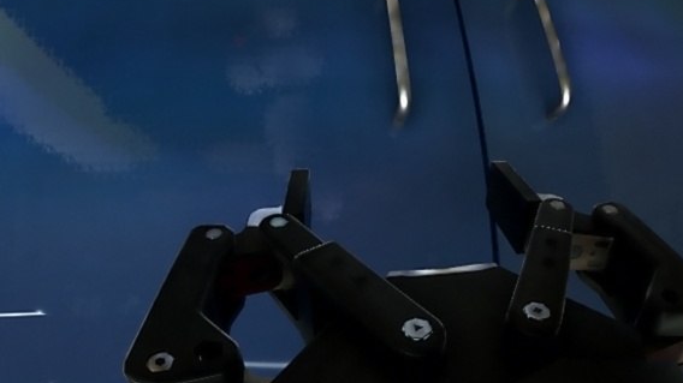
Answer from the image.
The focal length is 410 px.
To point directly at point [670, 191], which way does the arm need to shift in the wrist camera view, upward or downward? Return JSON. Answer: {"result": "down"}
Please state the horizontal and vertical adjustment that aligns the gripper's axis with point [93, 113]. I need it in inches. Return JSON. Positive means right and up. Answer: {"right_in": -7.5, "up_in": 0.1}
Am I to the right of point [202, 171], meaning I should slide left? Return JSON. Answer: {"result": true}
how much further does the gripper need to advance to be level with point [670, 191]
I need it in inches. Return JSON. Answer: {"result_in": 1.7}
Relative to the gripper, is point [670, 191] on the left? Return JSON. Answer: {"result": false}
